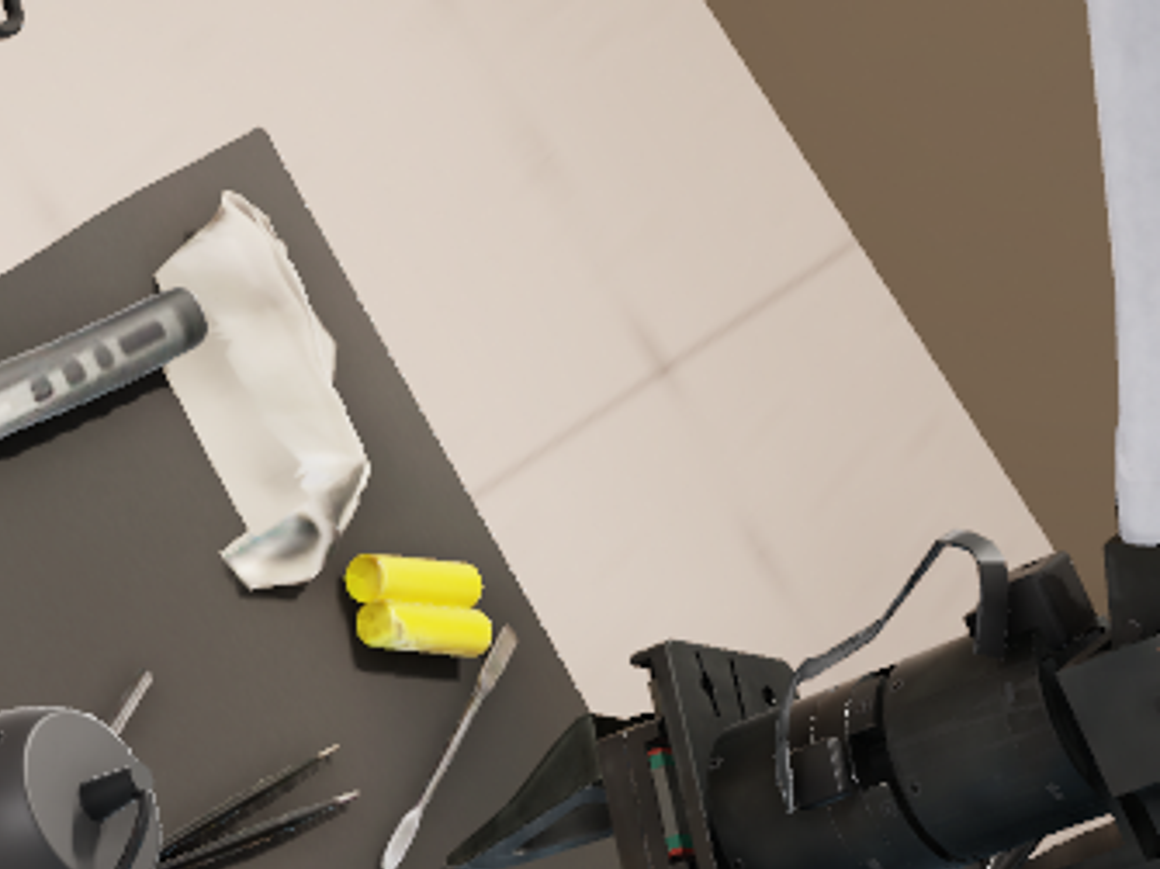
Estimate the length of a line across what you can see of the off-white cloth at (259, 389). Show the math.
Actual size ≈ 11.0 cm
Opposite edges: (207, 223), (318, 574)
Apparent size = √((318 − 207)² + (574 − 223)²) = 368 px
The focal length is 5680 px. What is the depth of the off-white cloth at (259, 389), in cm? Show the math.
Depth = focal length × actual size / apparent size = 5680 × 11.0 / 368 = 169.8 cm
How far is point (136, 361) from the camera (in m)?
1.619
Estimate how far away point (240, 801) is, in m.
1.601
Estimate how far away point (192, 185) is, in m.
1.705
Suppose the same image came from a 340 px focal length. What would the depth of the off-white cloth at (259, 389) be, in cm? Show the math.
Depth = focal length × actual size / apparent size = 340 × 11.0 / 368 = 10.2 cm
